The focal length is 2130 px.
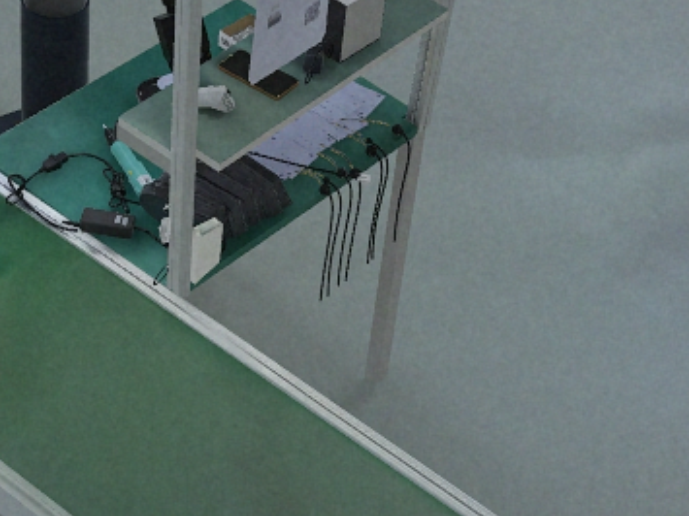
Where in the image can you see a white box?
(200, 243)

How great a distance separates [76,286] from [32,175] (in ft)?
1.039

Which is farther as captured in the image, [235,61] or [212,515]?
[235,61]

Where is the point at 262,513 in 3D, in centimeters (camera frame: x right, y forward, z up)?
(-14.6, 383.6, -45.8)

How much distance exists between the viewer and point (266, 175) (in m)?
4.335

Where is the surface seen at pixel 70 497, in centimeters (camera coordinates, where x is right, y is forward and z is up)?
(-48.9, 382.3, -42.8)

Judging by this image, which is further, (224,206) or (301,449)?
(224,206)

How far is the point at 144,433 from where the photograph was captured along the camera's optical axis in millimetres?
3948

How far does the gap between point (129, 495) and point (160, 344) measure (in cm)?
38.1

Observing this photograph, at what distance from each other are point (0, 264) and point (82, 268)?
0.160 metres

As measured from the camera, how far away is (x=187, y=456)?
391.6cm

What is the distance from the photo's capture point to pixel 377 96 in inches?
185.36

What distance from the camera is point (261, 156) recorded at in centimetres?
445.5

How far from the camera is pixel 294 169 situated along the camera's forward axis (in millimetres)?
4501

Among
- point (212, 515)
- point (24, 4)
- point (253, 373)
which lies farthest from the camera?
point (24, 4)

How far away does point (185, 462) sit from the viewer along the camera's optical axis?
3.906 meters

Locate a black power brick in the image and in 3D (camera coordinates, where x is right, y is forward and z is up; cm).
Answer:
(125, 229), at (-44.0, 428.6, 5.7)

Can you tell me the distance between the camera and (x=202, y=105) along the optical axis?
4.077m

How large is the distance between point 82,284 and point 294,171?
55.0 centimetres
